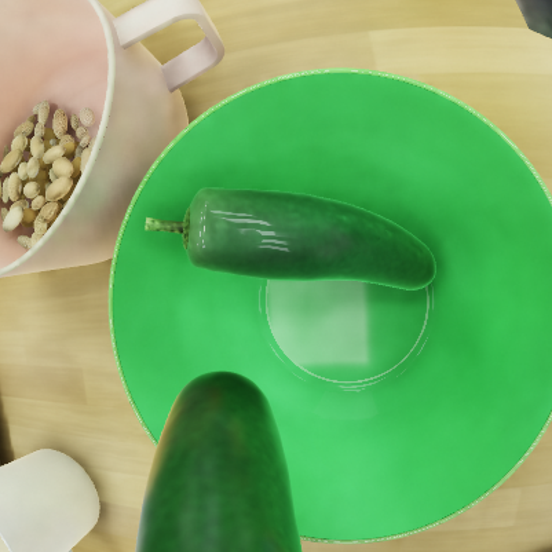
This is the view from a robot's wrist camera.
Could you estimate how far the point at (346, 471) is from the camera?
Options: 3 inches | 6 inches | 22 inches | 12 inches
-> 6 inches
Depth to the point at (289, 273), please.
Options: 6 inches | 3 inches
-> 6 inches
Depth reading at the white mug seen at (57, 504)?
Options: 12 inches | 7 inches
-> 7 inches
